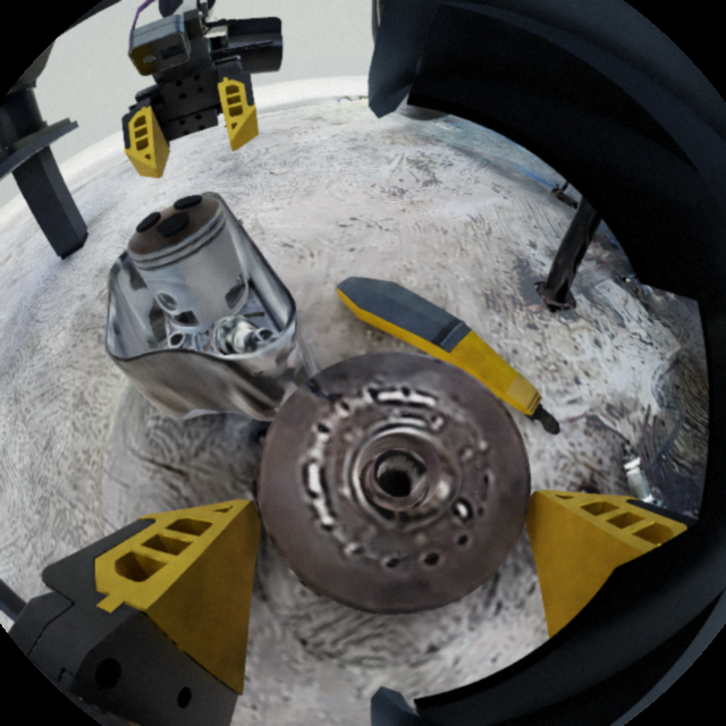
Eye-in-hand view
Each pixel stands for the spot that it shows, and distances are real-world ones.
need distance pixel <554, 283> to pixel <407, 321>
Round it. Approx. 0.11 meters.
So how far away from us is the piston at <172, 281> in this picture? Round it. Approx. 0.13 meters.
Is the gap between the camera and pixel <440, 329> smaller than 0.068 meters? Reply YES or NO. NO.
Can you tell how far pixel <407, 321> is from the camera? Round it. Approx. 0.16 meters.
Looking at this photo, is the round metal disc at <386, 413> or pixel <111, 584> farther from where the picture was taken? The round metal disc at <386, 413>.
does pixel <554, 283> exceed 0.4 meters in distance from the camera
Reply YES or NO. NO.
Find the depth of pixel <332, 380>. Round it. Approx. 0.11 meters.
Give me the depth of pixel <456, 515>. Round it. Approx. 0.08 meters.
